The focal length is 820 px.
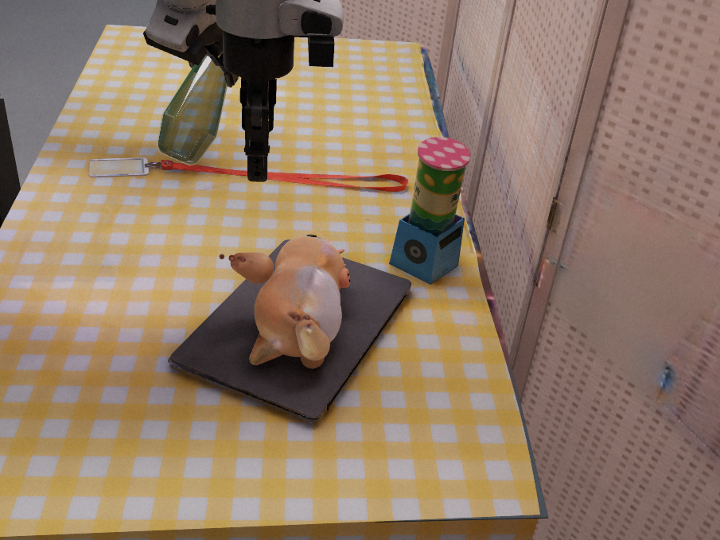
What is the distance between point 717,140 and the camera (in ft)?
3.276

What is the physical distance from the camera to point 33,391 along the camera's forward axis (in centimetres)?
97.7

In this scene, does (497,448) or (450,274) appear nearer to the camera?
(497,448)

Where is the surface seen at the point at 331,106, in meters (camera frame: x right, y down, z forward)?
(-0.058, -0.332, 1.657)

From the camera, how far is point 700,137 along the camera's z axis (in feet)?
3.324

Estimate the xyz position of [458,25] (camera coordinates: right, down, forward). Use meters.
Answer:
(0.248, -0.615, 2.048)

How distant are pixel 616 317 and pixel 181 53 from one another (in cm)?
75.3

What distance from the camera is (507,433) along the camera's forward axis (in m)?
0.984

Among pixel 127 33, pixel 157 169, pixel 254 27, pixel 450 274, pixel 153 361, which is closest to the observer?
pixel 254 27

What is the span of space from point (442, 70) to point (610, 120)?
114.4 centimetres

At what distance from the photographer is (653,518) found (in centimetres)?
130.7

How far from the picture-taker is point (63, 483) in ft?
2.878

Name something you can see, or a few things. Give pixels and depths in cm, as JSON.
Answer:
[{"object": "green spray bottle", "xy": [202, 87], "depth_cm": 133.5}, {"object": "blue box", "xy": [412, 259], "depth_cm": 120.6}, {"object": "green can", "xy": [429, 204], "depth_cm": 113.1}, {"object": "red lanyard", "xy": [142, 166], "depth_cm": 140.3}, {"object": "orange plush animal", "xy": [301, 306], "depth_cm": 97.4}]

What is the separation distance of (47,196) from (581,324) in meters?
0.867

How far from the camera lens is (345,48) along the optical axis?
190.6cm

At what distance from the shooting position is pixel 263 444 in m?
0.941

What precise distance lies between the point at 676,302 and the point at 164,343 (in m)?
0.694

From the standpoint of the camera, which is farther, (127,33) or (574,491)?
(127,33)
